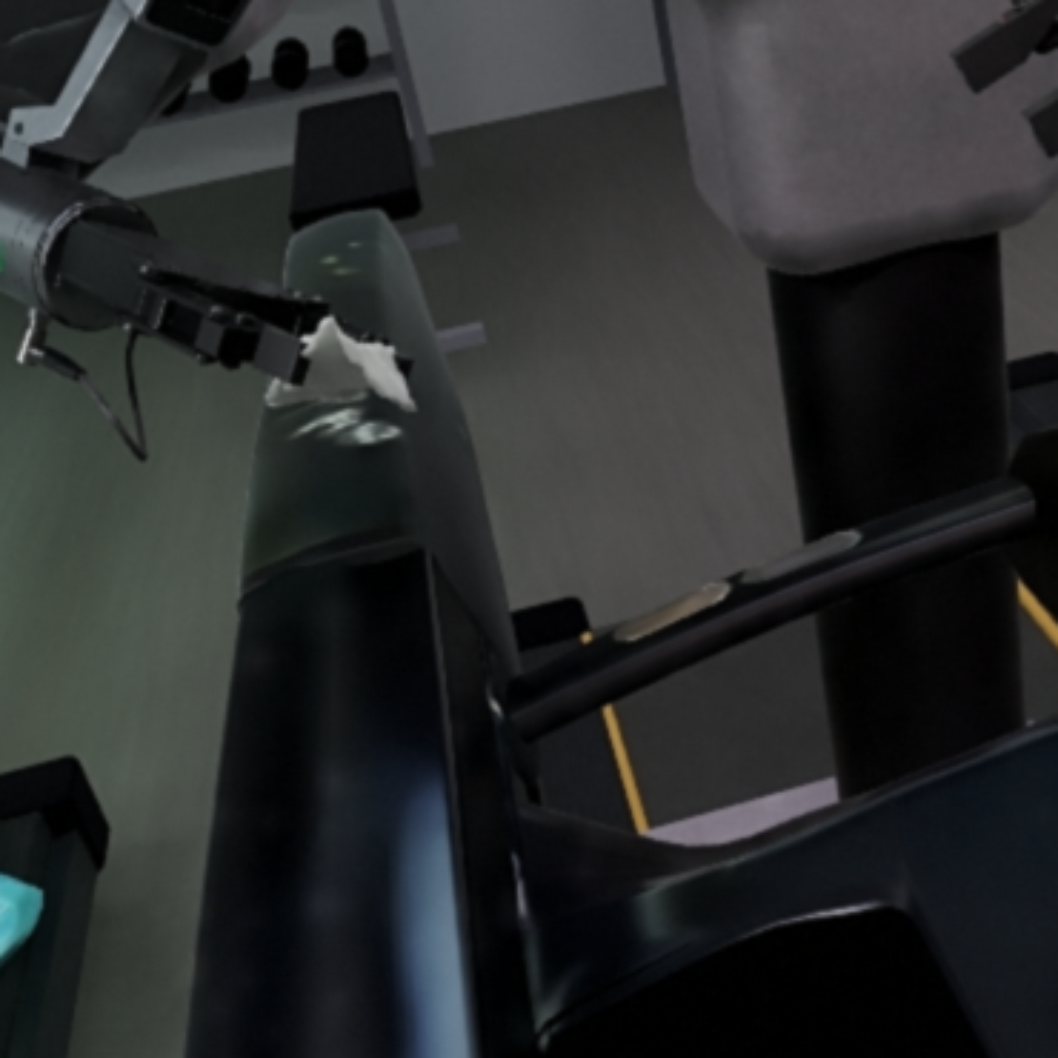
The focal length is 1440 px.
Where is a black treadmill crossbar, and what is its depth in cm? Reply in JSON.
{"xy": [539, 699], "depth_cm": 54.0}
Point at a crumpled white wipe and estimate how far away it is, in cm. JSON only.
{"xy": [327, 344], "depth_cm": 48.8}
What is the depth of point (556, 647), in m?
2.024
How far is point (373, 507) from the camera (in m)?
0.577
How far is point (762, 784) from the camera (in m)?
1.721
